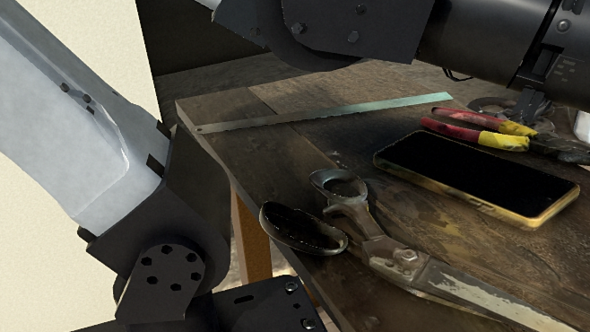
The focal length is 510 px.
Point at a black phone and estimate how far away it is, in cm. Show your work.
Pixel: (541, 199)
Endpoints: (383, 148), (561, 210)
Apparent size = √((561 - 383)² + (210 - 148)²) = 188 px
Actual size ≈ 17.0 cm
Distance = focal length × actual size / apparent size = 510 × 17.0 / 188 = 46.1 cm
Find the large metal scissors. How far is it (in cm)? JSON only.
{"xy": [414, 273], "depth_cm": 38.7}
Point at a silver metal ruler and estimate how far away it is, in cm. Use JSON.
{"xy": [206, 128], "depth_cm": 64.4}
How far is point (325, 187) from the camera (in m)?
0.516
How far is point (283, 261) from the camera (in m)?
0.994
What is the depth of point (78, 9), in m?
0.660
